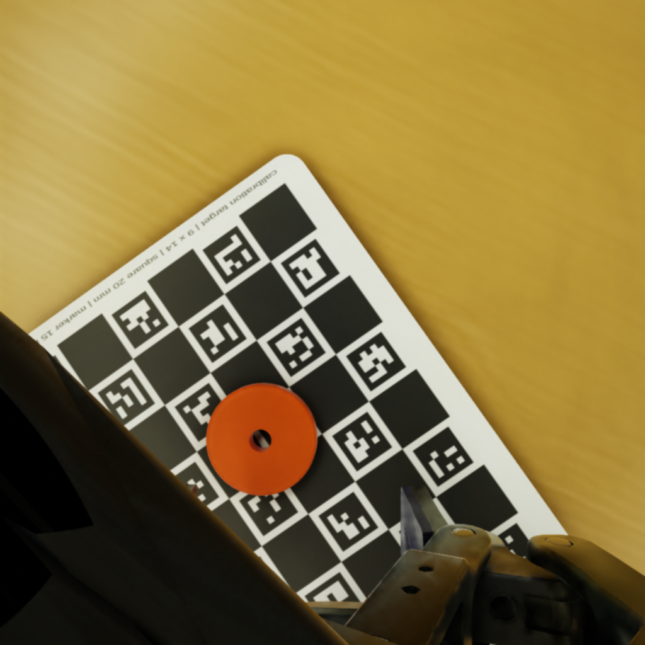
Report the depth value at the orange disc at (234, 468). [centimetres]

21 centimeters

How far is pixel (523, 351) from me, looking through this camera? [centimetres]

23 centimeters

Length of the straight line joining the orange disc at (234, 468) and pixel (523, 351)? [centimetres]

11 centimeters

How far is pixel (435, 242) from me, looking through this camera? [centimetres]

23 centimeters

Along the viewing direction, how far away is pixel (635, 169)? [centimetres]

23 centimeters

